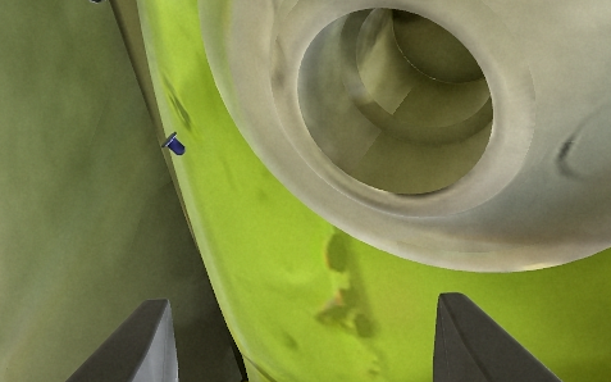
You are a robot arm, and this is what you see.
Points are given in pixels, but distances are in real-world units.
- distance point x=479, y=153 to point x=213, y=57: 0.065 m
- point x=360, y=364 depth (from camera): 0.256 m
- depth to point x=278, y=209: 0.239 m
